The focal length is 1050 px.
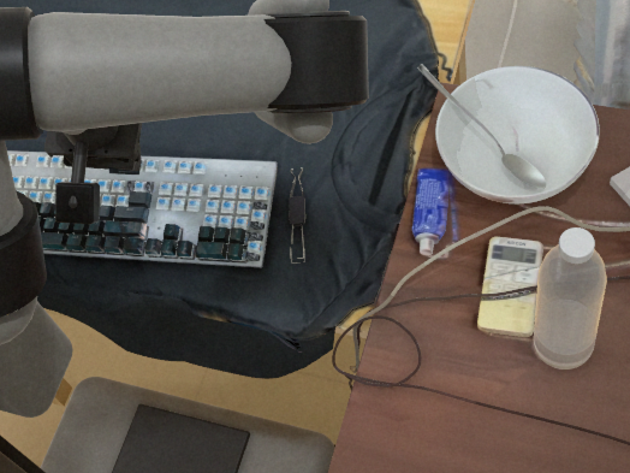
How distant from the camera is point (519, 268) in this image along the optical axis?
3.671 ft

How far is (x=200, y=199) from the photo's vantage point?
123.7 centimetres

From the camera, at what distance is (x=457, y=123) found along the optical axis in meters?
1.20

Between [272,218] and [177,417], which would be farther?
[177,417]

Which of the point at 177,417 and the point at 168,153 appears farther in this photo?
the point at 177,417

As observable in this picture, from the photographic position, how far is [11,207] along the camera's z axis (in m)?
0.74

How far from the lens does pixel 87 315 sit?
1254 millimetres

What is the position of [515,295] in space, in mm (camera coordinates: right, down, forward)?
(211, 62, 1105)

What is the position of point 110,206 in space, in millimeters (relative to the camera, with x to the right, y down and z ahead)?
(-244, -36, 1238)

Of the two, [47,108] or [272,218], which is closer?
[47,108]

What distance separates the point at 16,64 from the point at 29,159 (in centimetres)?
66.3

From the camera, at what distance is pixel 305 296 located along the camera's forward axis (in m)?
1.18

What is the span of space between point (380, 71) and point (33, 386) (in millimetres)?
585

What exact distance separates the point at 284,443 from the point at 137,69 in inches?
42.68

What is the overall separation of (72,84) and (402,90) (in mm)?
685

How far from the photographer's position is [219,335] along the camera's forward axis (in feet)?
4.07

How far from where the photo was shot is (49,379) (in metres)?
1.05
